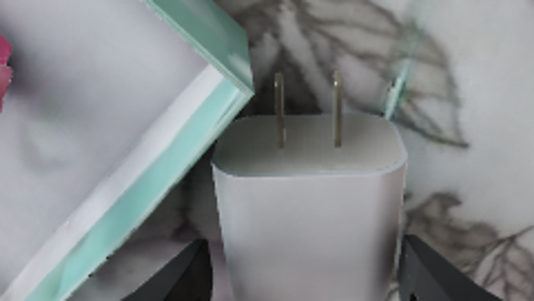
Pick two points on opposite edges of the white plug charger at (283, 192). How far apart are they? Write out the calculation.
Physical span ≈ 4.0 cm
Edge pixels: (217, 195), (402, 188)
Apparent span = sqrt((402 - 217)^2 + (195 - 188)^2) = 185 px
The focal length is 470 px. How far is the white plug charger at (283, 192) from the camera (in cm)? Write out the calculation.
Distance from the camera = focal length * physical span / apparent span = 470 * 4.0 / 185 = 10.2 cm
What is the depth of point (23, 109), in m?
0.120
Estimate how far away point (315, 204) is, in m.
0.097
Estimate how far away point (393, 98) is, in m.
0.118
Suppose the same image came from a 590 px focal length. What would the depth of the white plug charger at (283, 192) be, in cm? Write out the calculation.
Distance from the camera = focal length * physical span / apparent span = 590 * 4.0 / 185 = 12.8 cm
